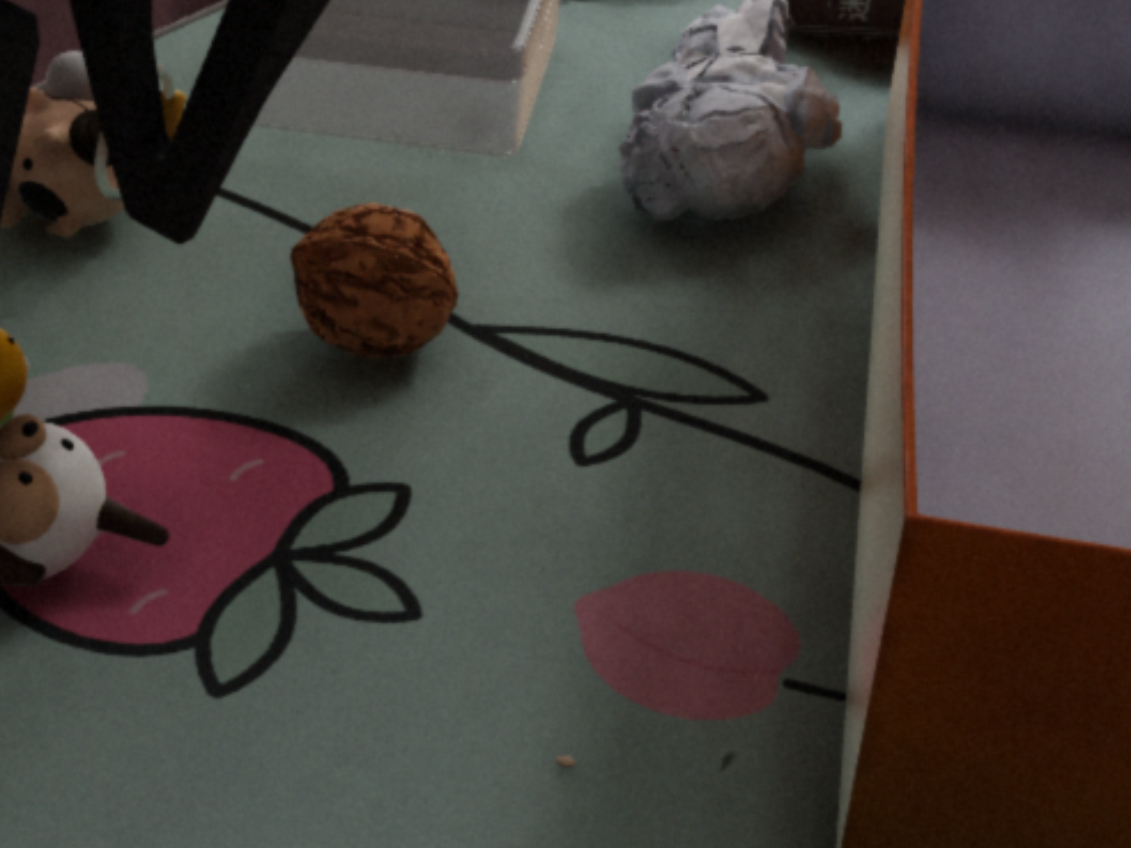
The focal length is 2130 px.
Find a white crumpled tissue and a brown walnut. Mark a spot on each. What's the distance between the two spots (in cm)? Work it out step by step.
White crumpled tissue: at (736, 143), depth ≈ 43.9 cm
Brown walnut: at (408, 297), depth ≈ 40.2 cm
Gap in the image plane ≈ 7.8 cm
Depth gap = 43.9 − 40.2 = 3.7 cm
Total distance = √(gap in the image plane² + depth gap²) = √(7.8² + 3.7²) = 8.6 cm
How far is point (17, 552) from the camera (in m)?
0.348
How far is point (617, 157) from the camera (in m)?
0.482
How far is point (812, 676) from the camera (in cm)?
34.4
